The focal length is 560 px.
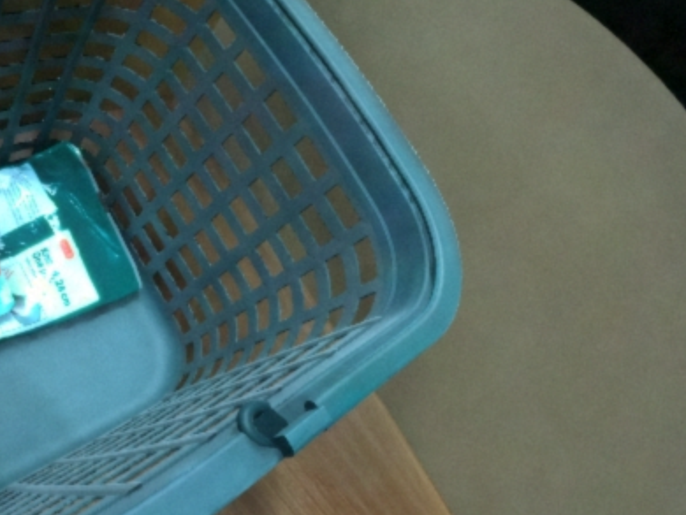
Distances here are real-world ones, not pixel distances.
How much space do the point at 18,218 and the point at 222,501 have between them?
318 mm

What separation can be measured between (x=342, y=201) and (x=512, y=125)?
188 mm

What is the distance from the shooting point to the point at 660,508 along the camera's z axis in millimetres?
463

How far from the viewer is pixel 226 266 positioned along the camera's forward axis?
1.252 feet

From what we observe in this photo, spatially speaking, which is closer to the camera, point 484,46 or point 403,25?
point 484,46

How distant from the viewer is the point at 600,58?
0.37 metres

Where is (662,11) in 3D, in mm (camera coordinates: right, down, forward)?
(10, -8, 14)

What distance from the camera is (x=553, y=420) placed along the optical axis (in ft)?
1.66

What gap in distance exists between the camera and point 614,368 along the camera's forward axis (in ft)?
1.48

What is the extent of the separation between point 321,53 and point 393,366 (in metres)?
0.18

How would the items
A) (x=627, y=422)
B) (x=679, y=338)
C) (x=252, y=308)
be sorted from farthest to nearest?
(x=627, y=422) > (x=679, y=338) > (x=252, y=308)

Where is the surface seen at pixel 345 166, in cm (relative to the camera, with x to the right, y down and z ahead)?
(0.2, -5.1, 31.3)

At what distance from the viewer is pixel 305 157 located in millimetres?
547

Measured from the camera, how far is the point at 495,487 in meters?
0.58

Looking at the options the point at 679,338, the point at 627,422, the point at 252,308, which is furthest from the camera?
the point at 627,422

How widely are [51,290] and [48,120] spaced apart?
0.13 metres

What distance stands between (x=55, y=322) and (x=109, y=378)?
0.06 metres

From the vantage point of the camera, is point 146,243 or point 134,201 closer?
point 146,243

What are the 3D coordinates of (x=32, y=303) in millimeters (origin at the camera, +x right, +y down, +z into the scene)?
(-223, 28, 359)

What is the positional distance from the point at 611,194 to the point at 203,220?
30.7 centimetres

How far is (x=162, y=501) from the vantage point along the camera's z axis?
14.3 cm

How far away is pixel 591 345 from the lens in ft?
1.50
